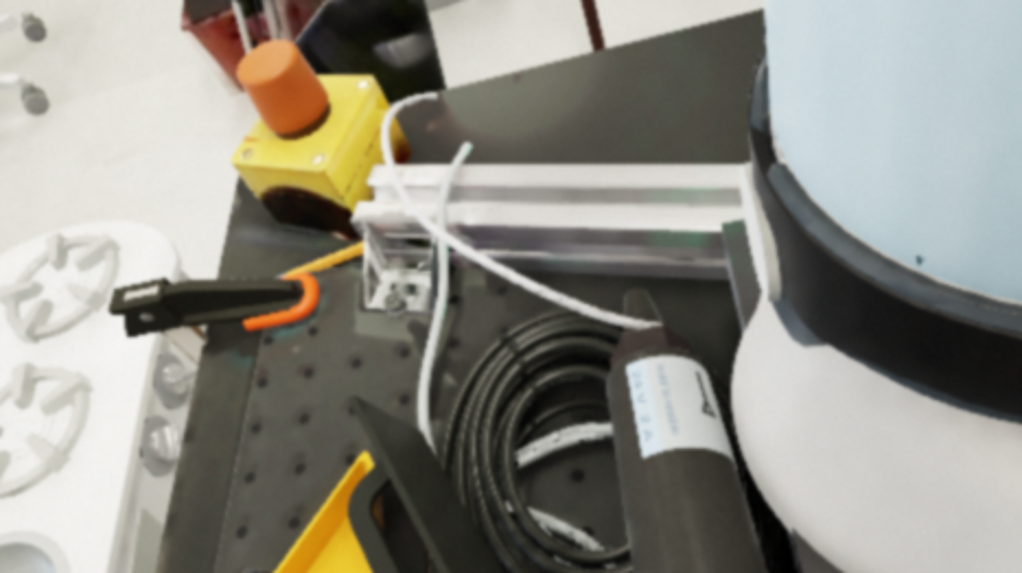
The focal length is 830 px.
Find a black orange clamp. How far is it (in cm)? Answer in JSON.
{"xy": [248, 300], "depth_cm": 44.1}
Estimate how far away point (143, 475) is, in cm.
78.8
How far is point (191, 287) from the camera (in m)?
0.433
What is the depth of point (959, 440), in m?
0.177
